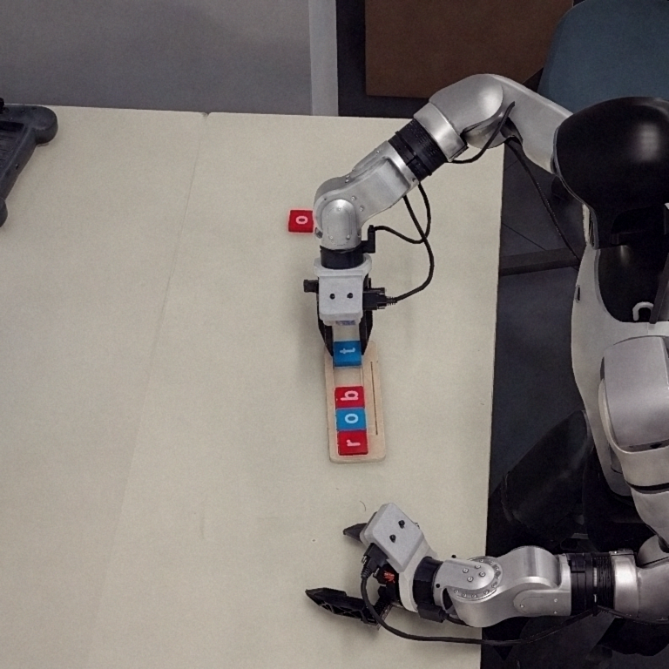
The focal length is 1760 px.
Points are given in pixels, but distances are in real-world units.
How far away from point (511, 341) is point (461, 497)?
1.22m

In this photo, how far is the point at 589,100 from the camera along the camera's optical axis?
273.0cm

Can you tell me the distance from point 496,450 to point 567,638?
39.35 inches

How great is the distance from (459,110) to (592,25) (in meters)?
1.02

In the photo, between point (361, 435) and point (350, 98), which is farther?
point (350, 98)

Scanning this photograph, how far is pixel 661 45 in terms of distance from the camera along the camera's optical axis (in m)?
2.81

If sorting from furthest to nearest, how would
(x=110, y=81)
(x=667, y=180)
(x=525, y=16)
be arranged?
1. (x=525, y=16)
2. (x=110, y=81)
3. (x=667, y=180)

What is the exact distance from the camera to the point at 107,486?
1940mm

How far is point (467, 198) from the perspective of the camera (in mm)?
2239

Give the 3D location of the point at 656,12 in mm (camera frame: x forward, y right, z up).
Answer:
(2871, 526, 526)

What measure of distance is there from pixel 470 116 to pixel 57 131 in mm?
678

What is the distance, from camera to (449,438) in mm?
1975

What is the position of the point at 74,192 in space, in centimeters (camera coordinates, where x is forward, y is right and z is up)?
(226.3, -33.5, 18.3)

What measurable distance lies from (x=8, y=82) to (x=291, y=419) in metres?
0.75

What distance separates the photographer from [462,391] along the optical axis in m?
2.02

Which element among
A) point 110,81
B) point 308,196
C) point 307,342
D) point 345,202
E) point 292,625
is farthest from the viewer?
point 110,81

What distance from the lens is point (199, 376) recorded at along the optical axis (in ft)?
6.71

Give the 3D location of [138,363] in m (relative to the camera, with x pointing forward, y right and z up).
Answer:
(2.061, -0.230, -0.034)

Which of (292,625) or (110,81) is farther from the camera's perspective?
(110,81)

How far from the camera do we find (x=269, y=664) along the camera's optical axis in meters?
1.78

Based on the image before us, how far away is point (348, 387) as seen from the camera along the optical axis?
2.01 meters

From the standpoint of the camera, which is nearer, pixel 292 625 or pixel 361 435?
pixel 292 625

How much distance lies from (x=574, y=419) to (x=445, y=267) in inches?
9.54
